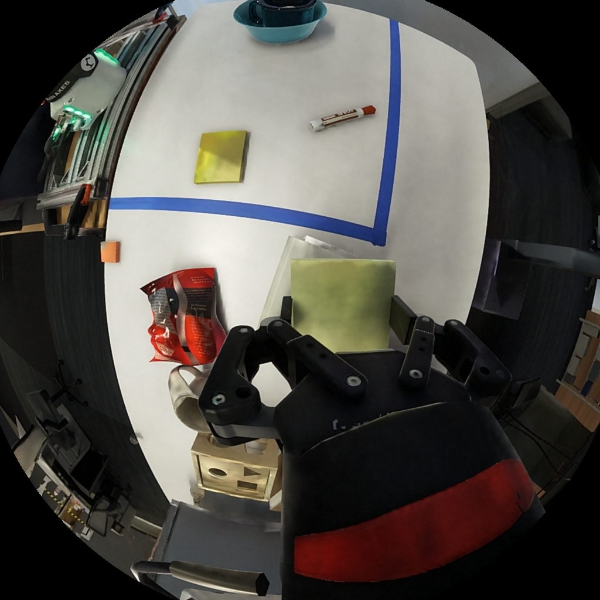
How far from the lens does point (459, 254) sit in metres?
0.35

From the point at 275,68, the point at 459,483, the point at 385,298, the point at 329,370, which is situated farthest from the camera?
the point at 275,68

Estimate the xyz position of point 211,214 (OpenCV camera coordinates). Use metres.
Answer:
(-0.141, -0.135, 0.318)

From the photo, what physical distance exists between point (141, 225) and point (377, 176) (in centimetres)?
41.3

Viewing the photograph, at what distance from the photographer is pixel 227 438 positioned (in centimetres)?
7.6

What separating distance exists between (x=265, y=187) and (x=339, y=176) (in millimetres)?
116

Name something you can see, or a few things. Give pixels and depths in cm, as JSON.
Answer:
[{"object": "marker", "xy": [346, 116], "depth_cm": 26.8}, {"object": "red snack bag", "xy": [180, 336], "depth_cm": 29.1}]

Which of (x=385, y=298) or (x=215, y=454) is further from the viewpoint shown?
(x=215, y=454)

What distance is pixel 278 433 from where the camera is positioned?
0.224ft

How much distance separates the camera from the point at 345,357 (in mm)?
98

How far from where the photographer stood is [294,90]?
0.27 metres

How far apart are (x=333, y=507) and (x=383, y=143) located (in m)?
0.43

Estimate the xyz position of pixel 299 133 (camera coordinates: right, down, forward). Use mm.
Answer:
(-1, -266, 290)

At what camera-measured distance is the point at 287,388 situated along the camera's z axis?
0.40 meters

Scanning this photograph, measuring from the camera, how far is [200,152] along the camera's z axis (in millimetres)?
278

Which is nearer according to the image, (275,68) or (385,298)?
(385,298)

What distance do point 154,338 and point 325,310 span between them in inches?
10.49

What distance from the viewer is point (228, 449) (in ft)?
0.96
